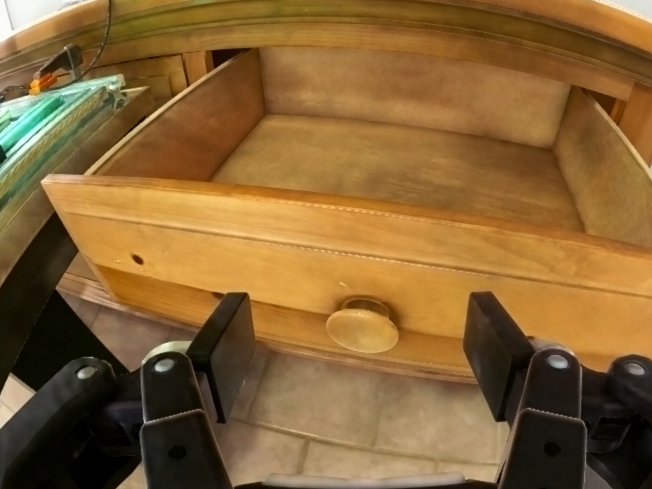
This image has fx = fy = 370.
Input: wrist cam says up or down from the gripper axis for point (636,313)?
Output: Down
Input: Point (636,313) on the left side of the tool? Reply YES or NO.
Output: NO
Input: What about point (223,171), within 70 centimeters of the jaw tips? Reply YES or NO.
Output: YES
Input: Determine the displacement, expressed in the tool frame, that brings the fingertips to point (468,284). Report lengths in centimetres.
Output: Right 6.1 centimeters, down 2.4 centimeters, forward 7.4 centimeters
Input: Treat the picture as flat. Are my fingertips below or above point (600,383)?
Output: Above
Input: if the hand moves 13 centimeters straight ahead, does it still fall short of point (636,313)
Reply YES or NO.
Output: NO
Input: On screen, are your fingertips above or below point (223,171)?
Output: Below
